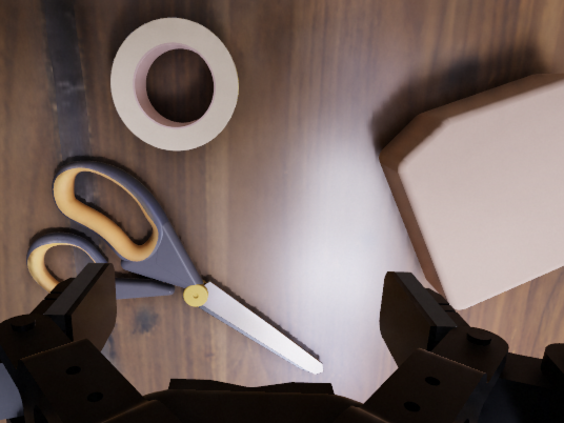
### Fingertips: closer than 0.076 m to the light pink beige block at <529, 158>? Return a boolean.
False

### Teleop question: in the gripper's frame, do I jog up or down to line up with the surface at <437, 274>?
It's down in the gripper's frame.

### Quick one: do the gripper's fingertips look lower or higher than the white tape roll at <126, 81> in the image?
The gripper's fingertips are lower in the image.

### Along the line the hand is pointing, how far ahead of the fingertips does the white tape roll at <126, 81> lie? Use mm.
Around 99 mm forward.

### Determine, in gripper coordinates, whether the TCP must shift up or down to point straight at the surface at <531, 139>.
Shift up.

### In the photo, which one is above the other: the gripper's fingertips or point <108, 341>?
The gripper's fingertips appear above point <108, 341> in the photo.

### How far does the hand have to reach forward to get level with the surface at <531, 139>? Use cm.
Estimated 8.8 cm.

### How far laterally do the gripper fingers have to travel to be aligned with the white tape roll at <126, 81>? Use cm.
6.0 cm left, more or less.

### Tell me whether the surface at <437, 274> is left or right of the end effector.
Should be right.

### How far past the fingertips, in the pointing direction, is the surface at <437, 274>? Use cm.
9.1 cm forward.

